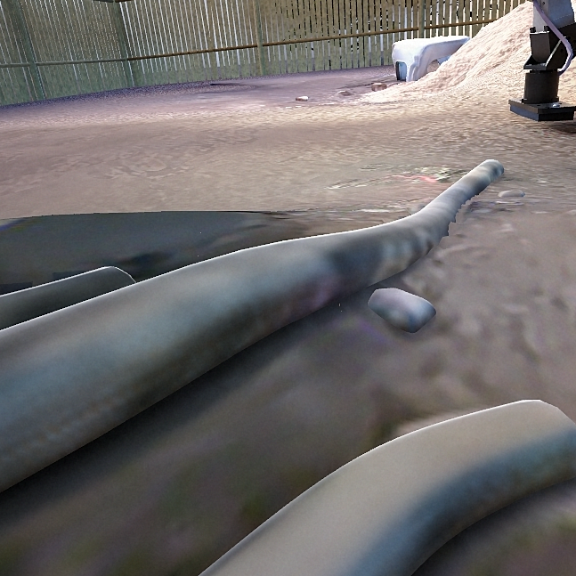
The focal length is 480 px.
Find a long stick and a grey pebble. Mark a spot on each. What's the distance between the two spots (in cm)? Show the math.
Long stick: pixel (68, 395), depth: about 9.2 cm
Grey pebble: pixel (396, 309), depth: about 17.8 cm
Difference across the image: about 8.2 cm
Depth difference = 17.8 - 9.2 = 8.6 cm
Straight-line distance = sqrt(difference across the image^2 + depth difference^2) = sqrt(8.2^2 + 8.6^2) = 11.9 cm
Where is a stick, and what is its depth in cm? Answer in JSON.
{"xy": [359, 503], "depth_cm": 8.0}
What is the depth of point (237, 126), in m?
1.214
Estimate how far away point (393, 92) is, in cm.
172.4
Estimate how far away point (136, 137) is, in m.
1.197
